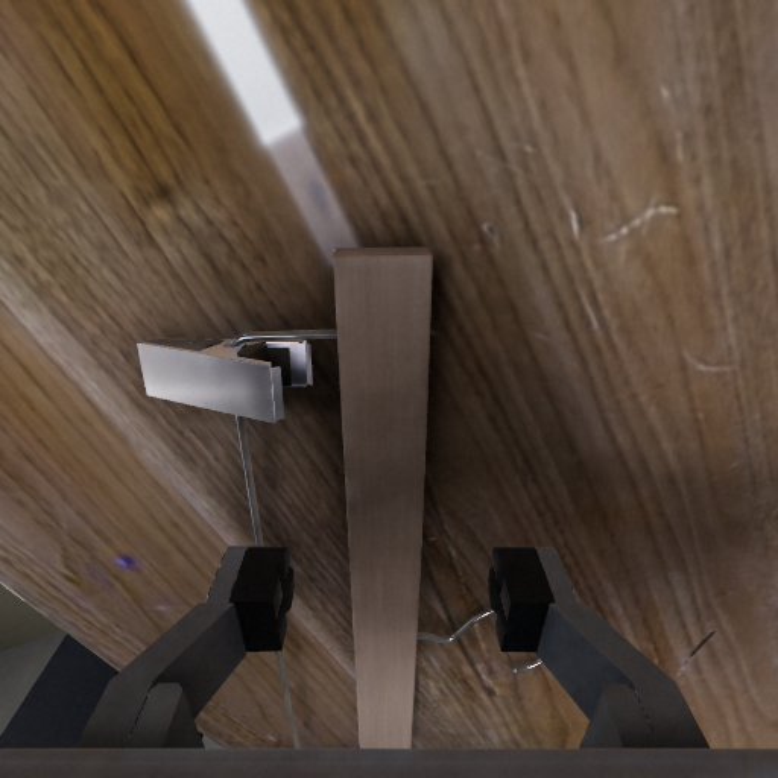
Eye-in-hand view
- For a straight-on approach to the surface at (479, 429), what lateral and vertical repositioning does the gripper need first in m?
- right: 0.033 meters / up: 0.001 meters
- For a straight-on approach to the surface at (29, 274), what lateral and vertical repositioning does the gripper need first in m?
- left: 0.111 meters / up: 0.058 meters
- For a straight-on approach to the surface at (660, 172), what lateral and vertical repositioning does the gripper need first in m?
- right: 0.075 meters / up: 0.086 meters
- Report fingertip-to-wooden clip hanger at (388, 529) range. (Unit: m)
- about 0.057 meters
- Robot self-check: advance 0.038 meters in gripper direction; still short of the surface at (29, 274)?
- yes
